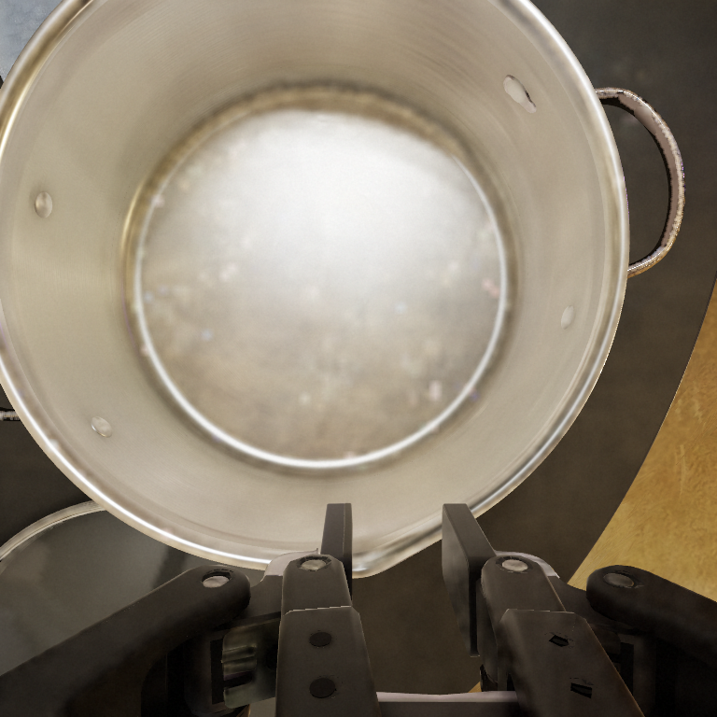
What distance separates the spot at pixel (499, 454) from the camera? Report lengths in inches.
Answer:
8.3 inches
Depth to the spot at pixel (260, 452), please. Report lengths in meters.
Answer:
0.296 meters
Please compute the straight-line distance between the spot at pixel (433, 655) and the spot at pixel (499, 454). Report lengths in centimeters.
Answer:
17.5 centimeters
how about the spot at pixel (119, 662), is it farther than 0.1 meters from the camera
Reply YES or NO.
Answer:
NO
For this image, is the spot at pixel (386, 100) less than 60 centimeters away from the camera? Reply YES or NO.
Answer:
YES
